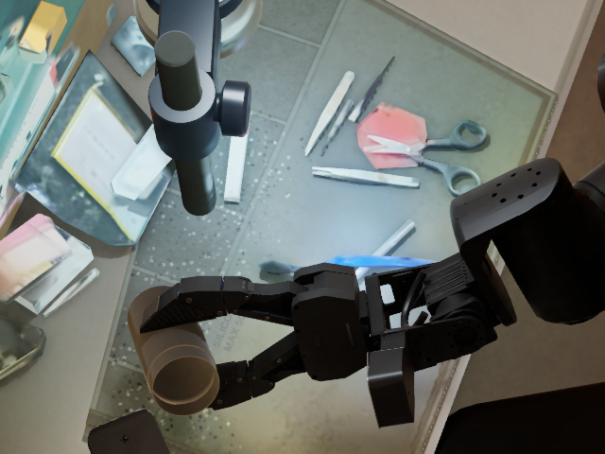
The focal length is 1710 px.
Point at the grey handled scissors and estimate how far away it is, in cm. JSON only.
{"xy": [390, 151], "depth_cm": 159.2}
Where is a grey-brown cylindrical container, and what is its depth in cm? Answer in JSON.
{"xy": [194, 387], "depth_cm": 141.8}
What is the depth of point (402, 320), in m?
1.40
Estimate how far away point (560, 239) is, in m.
1.34
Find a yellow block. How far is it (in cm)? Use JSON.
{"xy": [46, 38], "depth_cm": 148.8}
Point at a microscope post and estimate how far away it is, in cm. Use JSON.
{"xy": [174, 74], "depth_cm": 132.6}
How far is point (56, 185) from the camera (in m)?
1.55
